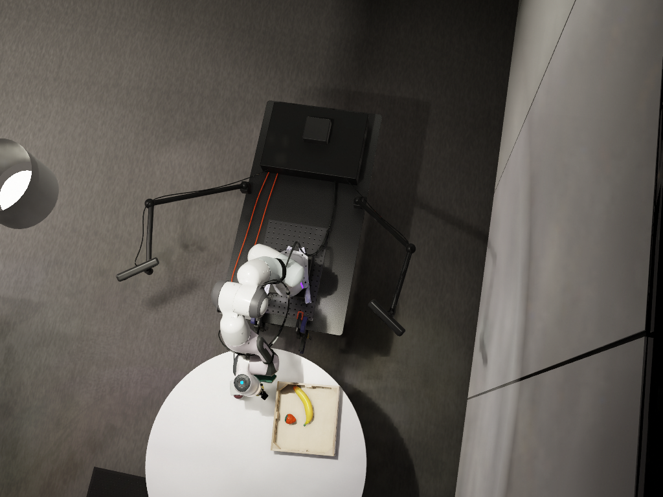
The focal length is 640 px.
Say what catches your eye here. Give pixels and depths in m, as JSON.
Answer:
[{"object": "wooden crate", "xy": [285, 434], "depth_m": 2.883}]

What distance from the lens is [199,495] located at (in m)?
2.85

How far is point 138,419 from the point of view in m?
3.72

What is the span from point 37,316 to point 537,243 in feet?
10.26

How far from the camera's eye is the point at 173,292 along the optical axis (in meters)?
3.90

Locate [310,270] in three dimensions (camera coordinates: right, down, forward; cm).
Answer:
(-10.0, 10.3, 304.7)

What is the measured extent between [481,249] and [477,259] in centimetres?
6.8

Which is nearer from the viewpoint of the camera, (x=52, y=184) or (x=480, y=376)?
(x=52, y=184)

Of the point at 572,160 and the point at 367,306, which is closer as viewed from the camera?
the point at 572,160

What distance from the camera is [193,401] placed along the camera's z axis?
2.97m

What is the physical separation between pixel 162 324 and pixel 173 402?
0.96 metres

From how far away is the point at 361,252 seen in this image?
12.619 feet

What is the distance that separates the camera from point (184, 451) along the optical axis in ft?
9.55

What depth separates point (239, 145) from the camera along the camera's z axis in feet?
13.50

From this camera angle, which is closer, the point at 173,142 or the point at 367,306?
the point at 367,306

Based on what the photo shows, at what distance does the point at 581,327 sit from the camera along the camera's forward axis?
4.630 feet

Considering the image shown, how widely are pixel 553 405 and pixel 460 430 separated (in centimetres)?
207.3

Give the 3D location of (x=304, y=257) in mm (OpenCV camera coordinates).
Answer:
(-126, 41, 3012)
